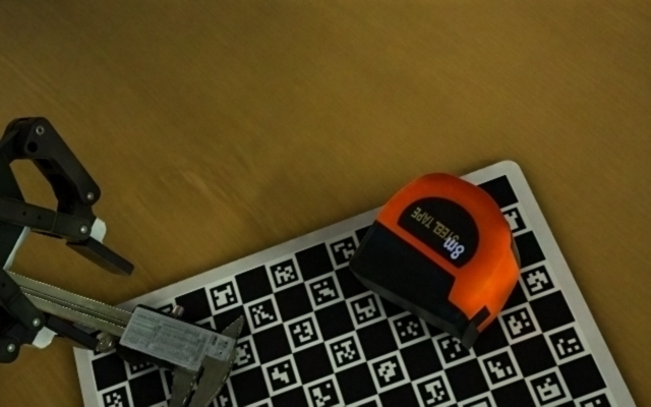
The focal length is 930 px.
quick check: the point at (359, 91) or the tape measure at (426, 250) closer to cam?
tape measure at (426, 250)
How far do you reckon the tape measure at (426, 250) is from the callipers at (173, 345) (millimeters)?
161
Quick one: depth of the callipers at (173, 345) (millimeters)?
548
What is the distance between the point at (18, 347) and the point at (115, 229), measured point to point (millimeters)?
139
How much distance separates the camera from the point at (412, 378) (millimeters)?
530
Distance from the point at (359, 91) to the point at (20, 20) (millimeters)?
276
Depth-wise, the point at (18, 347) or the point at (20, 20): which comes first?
point at (18, 347)
